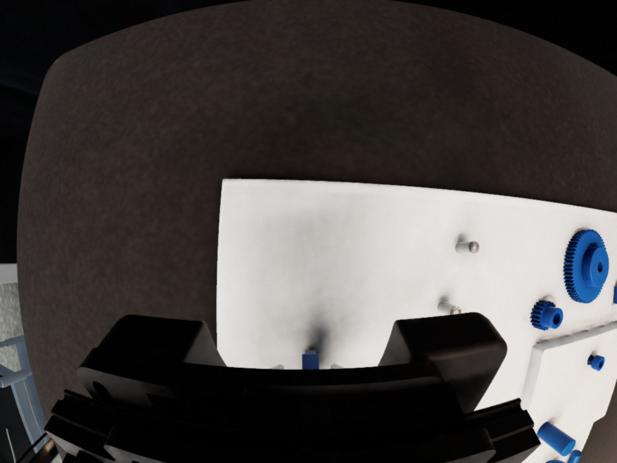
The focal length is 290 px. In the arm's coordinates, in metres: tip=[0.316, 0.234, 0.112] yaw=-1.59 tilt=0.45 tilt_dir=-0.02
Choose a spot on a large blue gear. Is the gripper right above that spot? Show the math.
Large blue gear: pixel (587, 246)
Going straight down, the gripper lands at: (307, 357)
Gap right in the picture ≈ 0.230 m
Gap up in the picture ≈ 0.061 m
Picture right, in the arm's axes = (cos(yaw), sin(yaw)) = (cos(-1.59), sin(-1.59)) = (-0.019, -1.000)
Picture up, in the arm's axes = (-sin(yaw), cos(yaw)) = (1.000, -0.019)
Move = gap right × picture right + gap up × picture up = 0.230 × (-0.019, -1.000) + 0.061 × (1.000, -0.019) = (0.057, -0.231) m
Goal = tip + move = (0.316, 0.234) + (0.057, -0.231) = (0.373, 0.003) m
Length of the move = √(0.057² + (-0.231)²) = 0.238 m
Lined up (within 0.02 m)? 0.238 ≥ 0.02, so no
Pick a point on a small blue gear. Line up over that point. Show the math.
Small blue gear: pixel (540, 317)
Going straight down, the gripper lands at: (307, 357)
Gap right in the picture ≈ 0.169 m
Gap up in the picture ≈ 0.012 m
Picture right, in the arm's axes = (cos(yaw), sin(yaw)) = (cos(-1.59), sin(-1.59)) = (-0.019, -1.000)
Picture up, in the arm's axes = (-sin(yaw), cos(yaw)) = (1.000, -0.019)
Move = gap right × picture right + gap up × picture up = 0.169 × (-0.019, -1.000) + 0.012 × (1.000, -0.019) = (0.009, -0.169) m
Goal = tip + move = (0.316, 0.234) + (0.009, -0.169) = (0.325, 0.065) m
Length of the move = √(0.009² + (-0.169)²) = 0.169 m
Lined up to begin with (within 0.02 m)? 0.169 ≥ 0.02, so no
